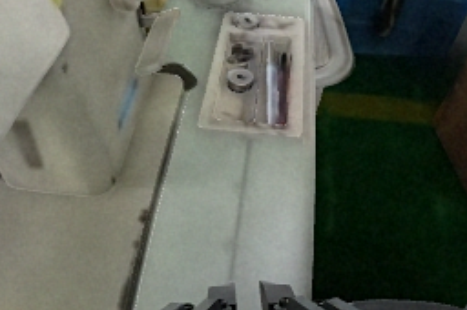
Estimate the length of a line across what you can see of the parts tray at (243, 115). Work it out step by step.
Physical span ≈ 9.1 cm
Opposite edges: (210, 69), (302, 78)
Span in the image = √((302 − 210)² + (78 − 69)²) = 92 px
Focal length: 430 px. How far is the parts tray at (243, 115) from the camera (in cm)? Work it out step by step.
Depth = focal length × physical span / span in the image = 430 × 9.1 / 92 = 42.5 cm
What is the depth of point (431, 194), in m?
1.216
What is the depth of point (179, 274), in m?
0.299
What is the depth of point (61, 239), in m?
0.311
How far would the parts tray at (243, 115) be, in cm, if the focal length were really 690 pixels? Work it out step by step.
Depth = focal length × physical span / span in the image = 690 × 9.1 / 92 = 68.2 cm
